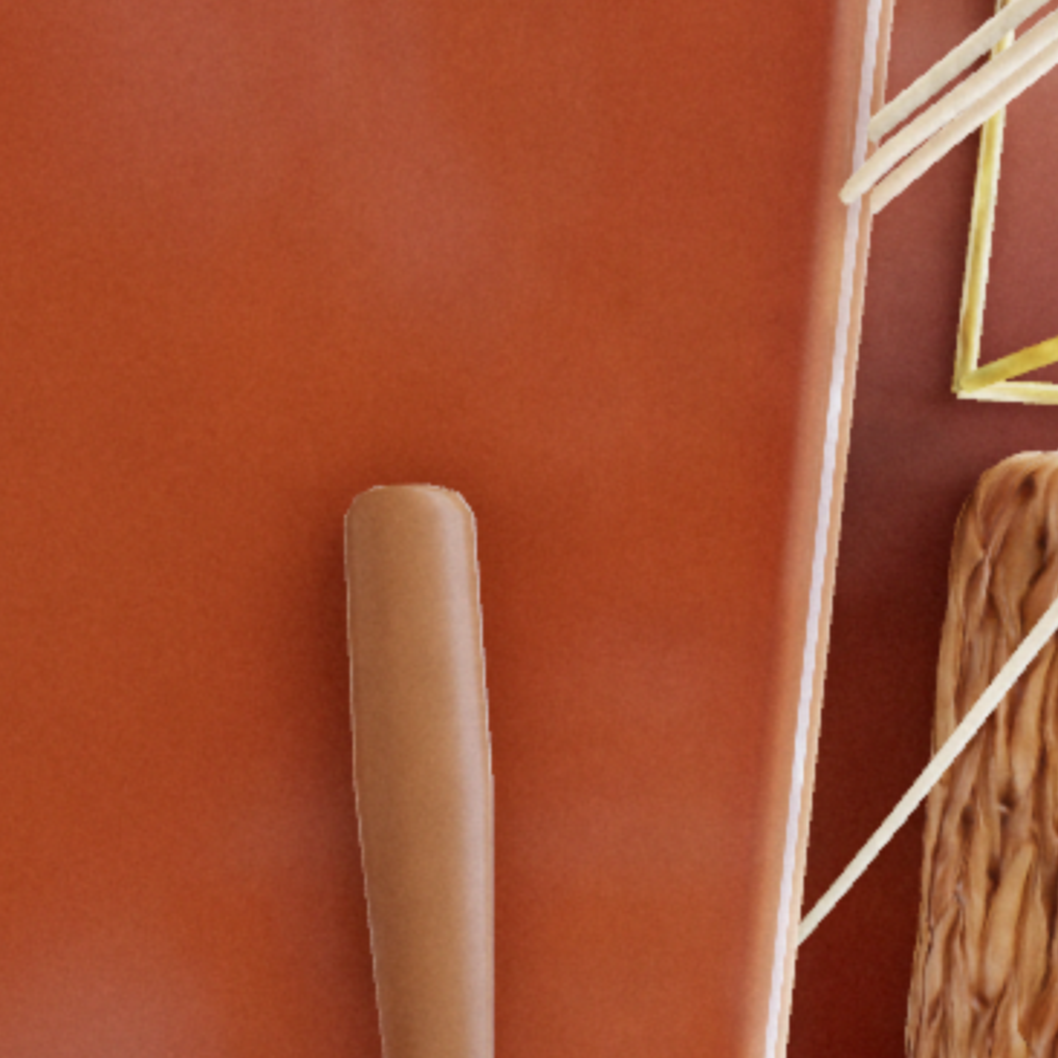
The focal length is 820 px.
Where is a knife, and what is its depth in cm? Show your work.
Pixel: (426, 1047)
Edge pixels: (375, 982), (490, 977)
Apparent size = sqrt((490 - 375)^2 + (982 - 977)^2) = 115 px
Actual size: about 1.6 cm
Distance from the camera = focal length * actual size / apparent size = 820 * 1.6 / 115 = 11.4 cm
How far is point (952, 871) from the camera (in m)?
0.234
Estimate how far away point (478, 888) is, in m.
0.110
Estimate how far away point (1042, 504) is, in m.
0.205
